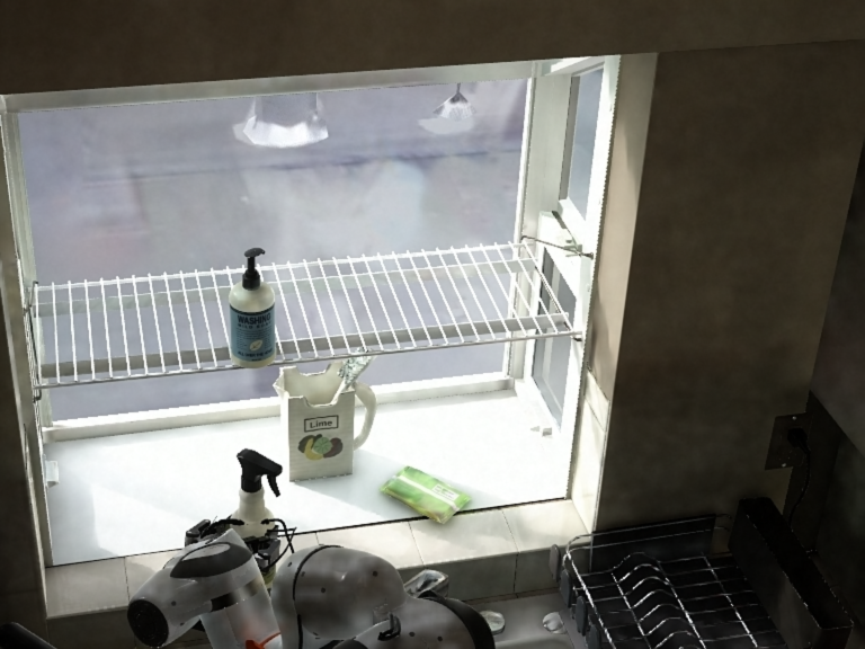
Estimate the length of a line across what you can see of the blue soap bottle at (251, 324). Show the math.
Actual span ≈ 6.6 cm
Opposite edges: (229, 325), (274, 323)
Span in pixels = sqrt((274 - 229)^2 + (325 - 323)^2) = 45 px
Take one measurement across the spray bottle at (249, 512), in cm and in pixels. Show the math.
Actual span ≈ 5.6 cm
Opposite edges: (234, 512), (271, 512)
Span in pixels = 271 - 234 = 37 px
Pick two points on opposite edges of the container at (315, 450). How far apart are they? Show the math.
Actual span ≈ 18.1 cm
Opposite edges: (322, 372), (335, 477)
Span in pixels = sqrt((335 - 322)^2 + (477 - 372)^2) = 106 px
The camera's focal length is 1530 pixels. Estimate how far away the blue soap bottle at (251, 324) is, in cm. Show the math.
Distance = focal length * actual span / span in pixels = 1530 * 6.6 / 45 = 224.4 cm
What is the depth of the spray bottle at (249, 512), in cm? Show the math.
Distance = focal length * actual span / span in pixels = 1530 * 5.6 / 37 = 231.6 cm
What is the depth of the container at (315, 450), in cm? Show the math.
Distance = focal length * actual span / span in pixels = 1530 * 18.1 / 106 = 261.3 cm
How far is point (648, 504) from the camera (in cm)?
246.1
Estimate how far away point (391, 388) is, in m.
2.766
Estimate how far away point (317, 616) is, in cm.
177.5
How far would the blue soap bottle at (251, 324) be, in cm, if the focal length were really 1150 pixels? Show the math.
Distance = focal length * actual span / span in pixels = 1150 * 6.6 / 45 = 168.7 cm
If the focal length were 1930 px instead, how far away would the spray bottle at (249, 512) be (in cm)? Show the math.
Distance = focal length * actual span / span in pixels = 1930 * 5.6 / 37 = 292.1 cm
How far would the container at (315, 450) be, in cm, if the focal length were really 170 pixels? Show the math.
Distance = focal length * actual span / span in pixels = 170 * 18.1 / 106 = 29.0 cm
